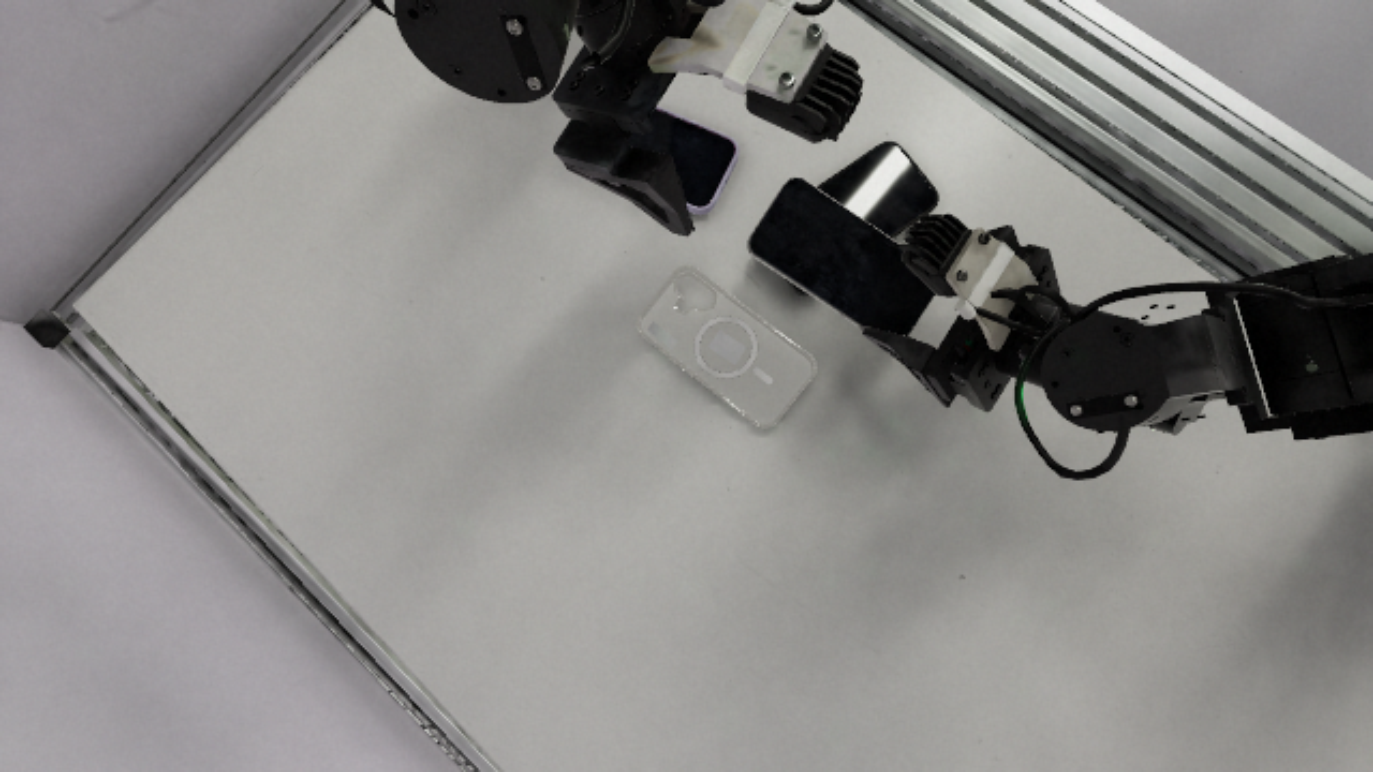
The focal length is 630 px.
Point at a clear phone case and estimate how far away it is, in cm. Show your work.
Location: (749, 350)
Edge pixels: (657, 291), (795, 400)
Apparent span = sqrt((795 - 657)**2 + (400 - 291)**2) = 176 px
Physical span ~ 15.4 cm
Depth = focal length * physical span / apparent span = 630 * 15.4 / 176 = 55.1 cm
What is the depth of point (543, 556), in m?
0.534
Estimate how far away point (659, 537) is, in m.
0.530
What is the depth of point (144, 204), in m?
0.629
